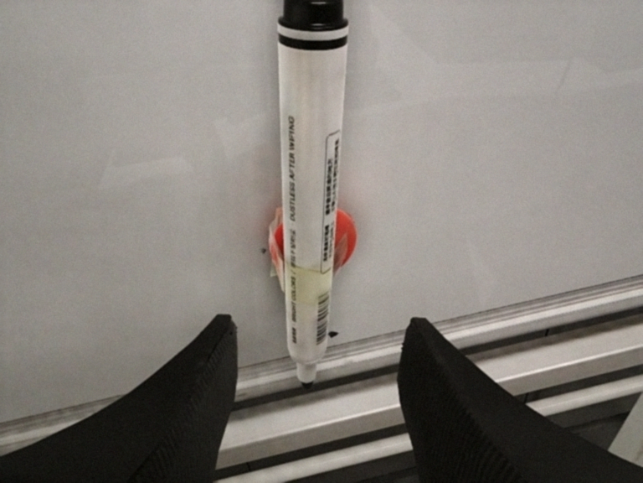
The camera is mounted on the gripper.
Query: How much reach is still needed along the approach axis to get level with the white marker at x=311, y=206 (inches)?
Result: 0.3 inches
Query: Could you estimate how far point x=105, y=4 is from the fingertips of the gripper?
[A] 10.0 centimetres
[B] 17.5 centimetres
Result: [A] 10.0 centimetres
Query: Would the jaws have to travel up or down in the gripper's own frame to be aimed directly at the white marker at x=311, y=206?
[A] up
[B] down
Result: [A] up
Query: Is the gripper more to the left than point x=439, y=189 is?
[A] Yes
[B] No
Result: [A] Yes
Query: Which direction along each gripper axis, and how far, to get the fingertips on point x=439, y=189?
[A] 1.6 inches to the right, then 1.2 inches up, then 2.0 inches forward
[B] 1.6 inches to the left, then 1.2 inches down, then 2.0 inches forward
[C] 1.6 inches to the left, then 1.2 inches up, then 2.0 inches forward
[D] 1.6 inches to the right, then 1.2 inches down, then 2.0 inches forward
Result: [A] 1.6 inches to the right, then 1.2 inches up, then 2.0 inches forward
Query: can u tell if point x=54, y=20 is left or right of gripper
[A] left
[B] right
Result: [A] left
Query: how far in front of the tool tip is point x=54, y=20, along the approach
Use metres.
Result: 0.014 metres
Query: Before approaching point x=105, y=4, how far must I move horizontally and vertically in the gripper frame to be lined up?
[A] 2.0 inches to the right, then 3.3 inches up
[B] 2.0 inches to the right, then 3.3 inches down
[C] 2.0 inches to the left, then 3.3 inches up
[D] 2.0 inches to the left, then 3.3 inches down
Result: [C] 2.0 inches to the left, then 3.3 inches up
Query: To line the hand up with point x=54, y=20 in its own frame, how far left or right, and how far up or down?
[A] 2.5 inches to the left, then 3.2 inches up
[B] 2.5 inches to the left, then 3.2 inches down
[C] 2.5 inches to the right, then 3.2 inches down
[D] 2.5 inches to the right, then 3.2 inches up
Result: [A] 2.5 inches to the left, then 3.2 inches up
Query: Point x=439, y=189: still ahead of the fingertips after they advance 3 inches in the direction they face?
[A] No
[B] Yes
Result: [A] No
